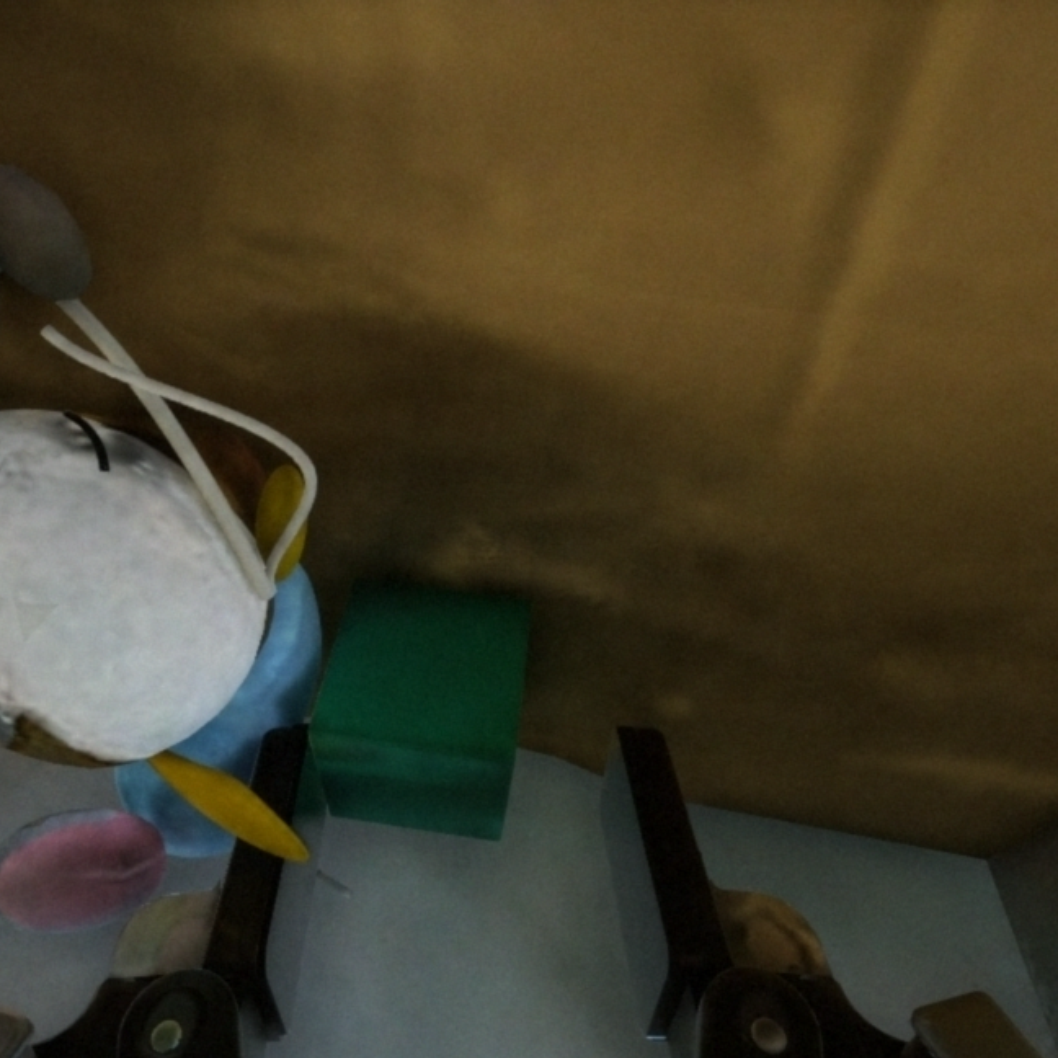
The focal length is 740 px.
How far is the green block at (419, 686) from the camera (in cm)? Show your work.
True size: about 3.9 cm
Edges: (399, 825), (435, 587)
Size in the image = sqrt((435 - 399)^2 + (825 - 587)^2) = 241 px
Depth = focal length * true size / size in the image = 740 * 3.9 / 241 = 12.0 cm
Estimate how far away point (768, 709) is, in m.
0.12
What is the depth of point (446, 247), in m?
0.07
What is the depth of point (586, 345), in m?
0.08
